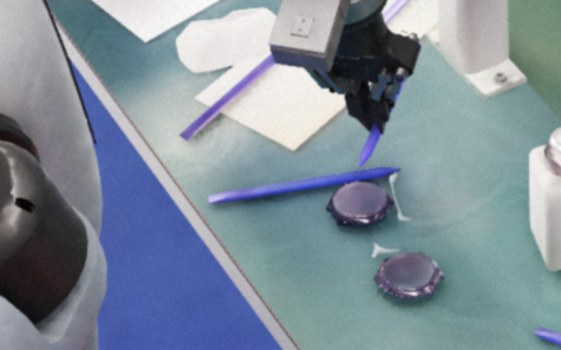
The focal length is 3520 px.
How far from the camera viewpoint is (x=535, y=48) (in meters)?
2.852

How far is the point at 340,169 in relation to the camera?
2762 mm

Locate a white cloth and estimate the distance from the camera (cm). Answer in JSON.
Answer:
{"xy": [223, 44], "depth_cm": 286.7}

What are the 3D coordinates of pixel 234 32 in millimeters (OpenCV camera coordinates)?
(-38, -116, 2871)

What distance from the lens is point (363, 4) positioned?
251.5cm

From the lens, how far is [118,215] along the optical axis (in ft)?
12.650

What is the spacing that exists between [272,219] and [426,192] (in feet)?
0.401

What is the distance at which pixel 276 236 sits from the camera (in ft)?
8.894

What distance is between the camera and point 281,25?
2.480m

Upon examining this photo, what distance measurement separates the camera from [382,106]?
2.663m

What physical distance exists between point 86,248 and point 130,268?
5.750ft

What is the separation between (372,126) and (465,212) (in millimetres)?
98

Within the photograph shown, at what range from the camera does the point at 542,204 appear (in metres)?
2.626

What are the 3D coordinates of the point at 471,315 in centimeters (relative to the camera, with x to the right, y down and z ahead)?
(14.3, 10.5, 263.2)
